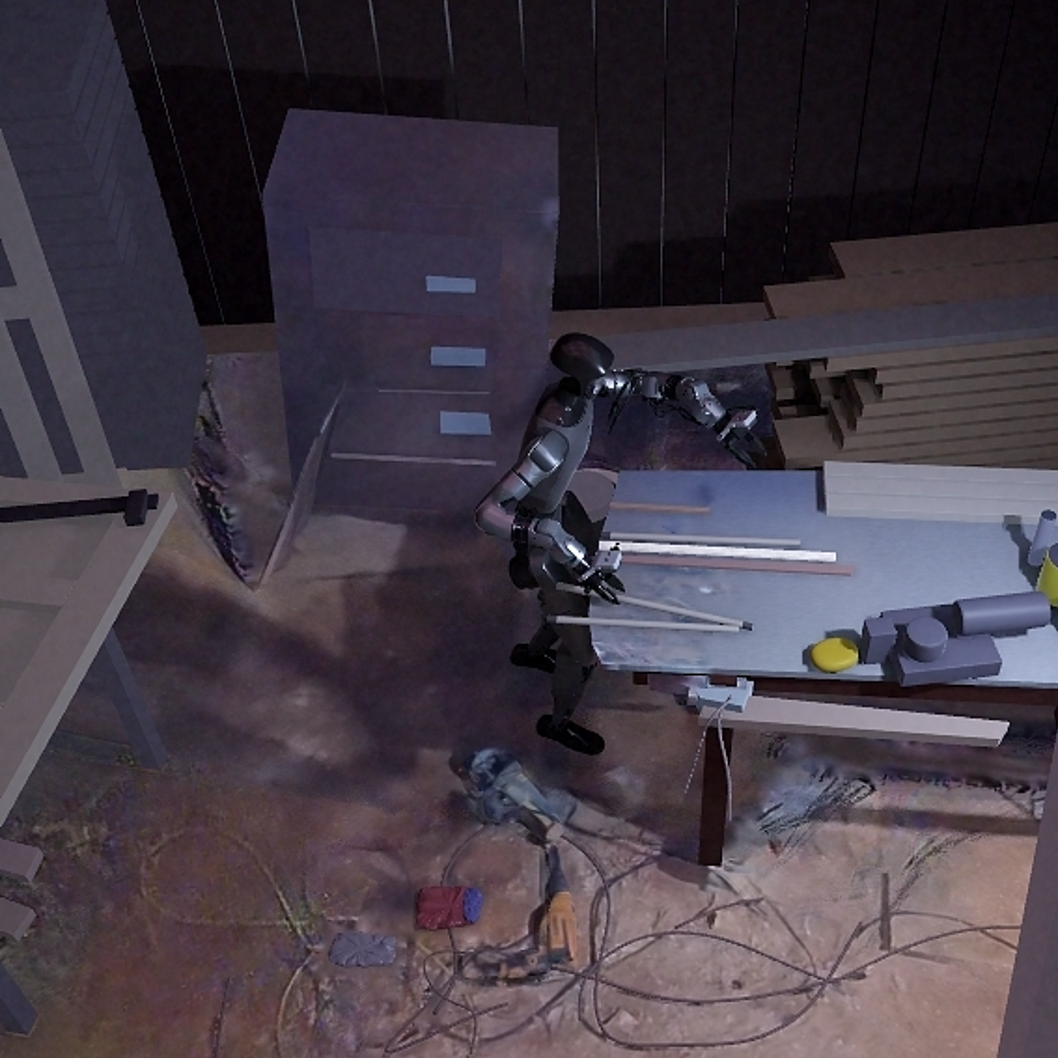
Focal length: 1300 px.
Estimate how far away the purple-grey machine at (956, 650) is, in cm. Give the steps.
True span ≈ 16.6 cm
Edges: (951, 602), (960, 678)
Span in pixels = √((960 − 951)² + (678 − 602)²) = 77 px
Distance = focal length × true span ÷ span in pixels = 1300 × 16.6 ÷ 77 = 280.3 cm
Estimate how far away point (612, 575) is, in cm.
298.5
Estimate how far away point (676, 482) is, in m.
3.288
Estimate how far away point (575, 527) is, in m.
3.413
